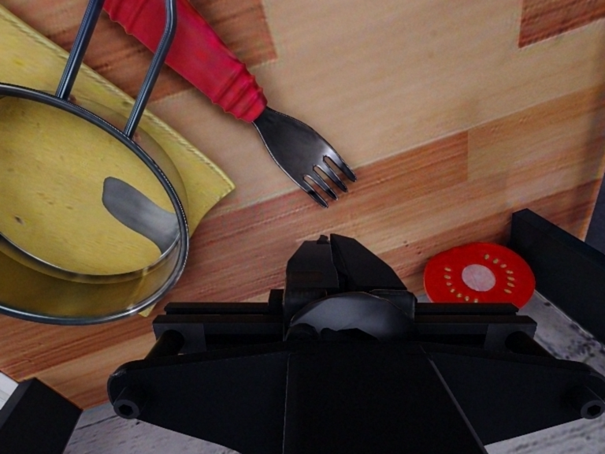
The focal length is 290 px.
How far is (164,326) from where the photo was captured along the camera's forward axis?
75 millimetres

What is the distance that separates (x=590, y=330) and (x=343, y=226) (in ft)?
0.472

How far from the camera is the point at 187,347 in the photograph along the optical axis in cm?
7.7

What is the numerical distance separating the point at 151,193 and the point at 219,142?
0.130ft

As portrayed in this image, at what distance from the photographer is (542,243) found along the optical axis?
0.549 ft

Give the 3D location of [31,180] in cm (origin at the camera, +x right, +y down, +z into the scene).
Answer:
(-11.5, -2.0, 12.2)

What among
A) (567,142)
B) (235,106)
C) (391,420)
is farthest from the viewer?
(567,142)

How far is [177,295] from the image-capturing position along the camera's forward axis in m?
0.174

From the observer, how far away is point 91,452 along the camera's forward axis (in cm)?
18.3

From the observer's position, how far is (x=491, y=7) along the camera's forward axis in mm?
125

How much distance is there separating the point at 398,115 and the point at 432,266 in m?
0.098

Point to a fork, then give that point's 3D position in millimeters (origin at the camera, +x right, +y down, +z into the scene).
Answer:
(299, 161), at (-1, -33, 143)

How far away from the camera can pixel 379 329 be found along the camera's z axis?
6.5 cm

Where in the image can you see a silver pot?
(61, 290)

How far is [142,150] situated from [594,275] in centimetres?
20.8

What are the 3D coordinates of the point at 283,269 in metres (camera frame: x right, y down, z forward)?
(-0.012, 0.026, 0.177)

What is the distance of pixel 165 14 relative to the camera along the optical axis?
9.6 cm

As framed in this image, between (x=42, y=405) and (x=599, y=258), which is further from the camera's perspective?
(x=42, y=405)

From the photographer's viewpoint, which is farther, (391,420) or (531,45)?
(531,45)
